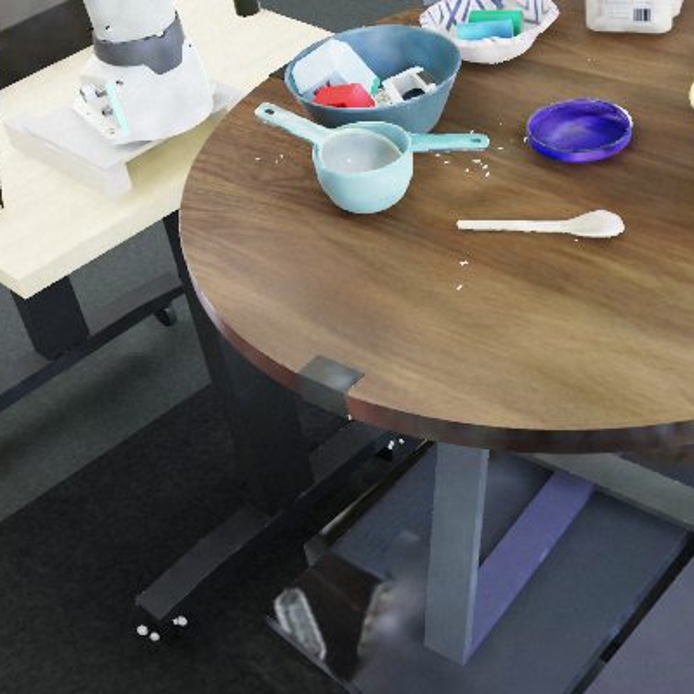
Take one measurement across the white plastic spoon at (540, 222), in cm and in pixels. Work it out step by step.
Real span: about 14.6 cm
Edges: (458, 222), (622, 222)
Span in the image = 622 - 458 = 164 px
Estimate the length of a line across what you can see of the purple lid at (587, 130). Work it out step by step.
Real span: about 10.2 cm
Edges: (526, 130), (631, 130)
Span in the image = 631 - 526 = 105 px
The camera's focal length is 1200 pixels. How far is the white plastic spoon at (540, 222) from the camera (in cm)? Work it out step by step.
Depth = focal length * real span / span in the image = 1200 * 14.6 / 164 = 106.8 cm
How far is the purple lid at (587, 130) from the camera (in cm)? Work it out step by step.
Depth = focal length * real span / span in the image = 1200 * 10.2 / 105 = 116.6 cm
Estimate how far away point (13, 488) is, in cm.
243.4
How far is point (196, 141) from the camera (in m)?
1.753
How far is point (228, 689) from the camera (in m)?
2.005
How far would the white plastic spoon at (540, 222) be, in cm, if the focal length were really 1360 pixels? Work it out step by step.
Depth = focal length * real span / span in the image = 1360 * 14.6 / 164 = 121.1 cm
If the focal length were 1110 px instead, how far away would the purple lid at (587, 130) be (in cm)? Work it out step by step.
Depth = focal length * real span / span in the image = 1110 * 10.2 / 105 = 107.8 cm
